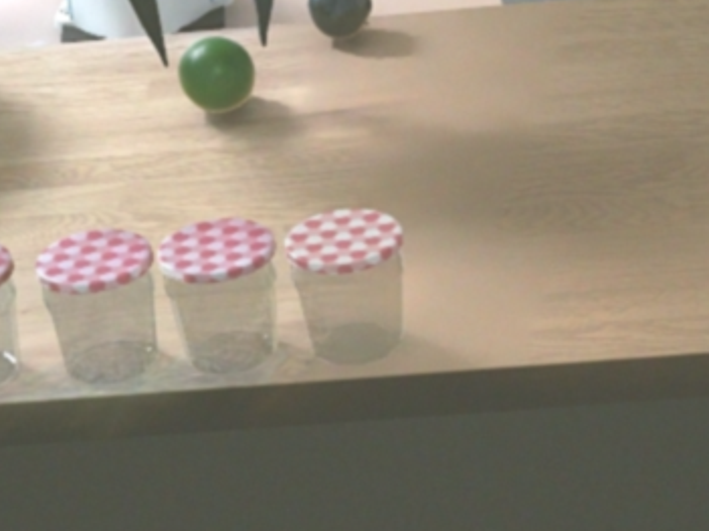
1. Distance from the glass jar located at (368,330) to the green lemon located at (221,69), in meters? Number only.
0.46
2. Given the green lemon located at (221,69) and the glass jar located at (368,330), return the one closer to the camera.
glass jar
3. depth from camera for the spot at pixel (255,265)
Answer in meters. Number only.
2.42
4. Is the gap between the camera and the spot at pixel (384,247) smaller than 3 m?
yes
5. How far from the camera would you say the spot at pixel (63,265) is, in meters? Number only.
2.45
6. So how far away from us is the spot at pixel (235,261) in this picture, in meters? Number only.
2.42
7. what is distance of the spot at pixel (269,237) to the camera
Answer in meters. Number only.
2.45
